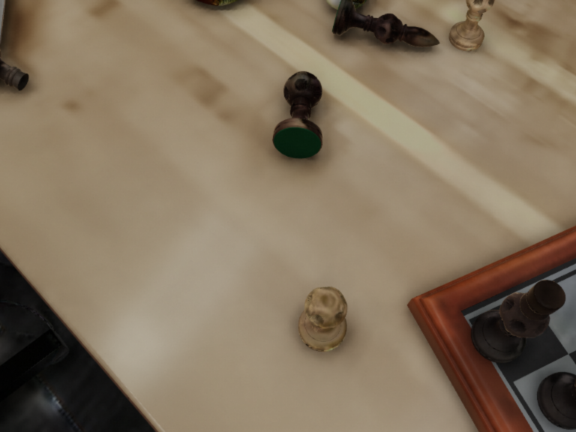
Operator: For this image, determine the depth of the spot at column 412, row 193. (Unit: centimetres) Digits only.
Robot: 41.3
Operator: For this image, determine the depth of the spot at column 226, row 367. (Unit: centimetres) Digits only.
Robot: 35.4
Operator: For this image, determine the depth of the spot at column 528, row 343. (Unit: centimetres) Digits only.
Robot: 34.2
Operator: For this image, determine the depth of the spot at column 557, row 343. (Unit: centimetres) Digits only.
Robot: 34.2
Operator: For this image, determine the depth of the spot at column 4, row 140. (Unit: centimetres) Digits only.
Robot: 43.3
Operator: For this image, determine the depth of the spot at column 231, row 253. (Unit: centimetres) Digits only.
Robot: 39.0
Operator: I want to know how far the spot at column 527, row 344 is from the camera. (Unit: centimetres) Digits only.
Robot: 34.1
